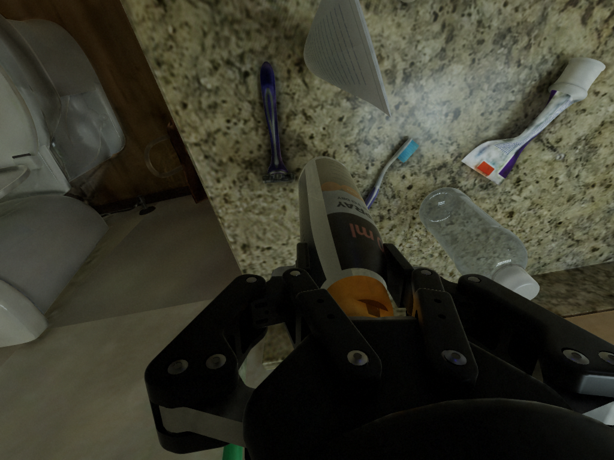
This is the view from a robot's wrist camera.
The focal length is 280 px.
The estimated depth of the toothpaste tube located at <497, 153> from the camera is 0.32 m.
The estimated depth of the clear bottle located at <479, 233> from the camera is 0.26 m.
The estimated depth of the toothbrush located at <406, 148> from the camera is 0.31 m.
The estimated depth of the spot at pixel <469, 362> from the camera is 0.07 m.
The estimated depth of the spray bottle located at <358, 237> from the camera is 0.15 m.
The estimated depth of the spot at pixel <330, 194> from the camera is 0.19 m.
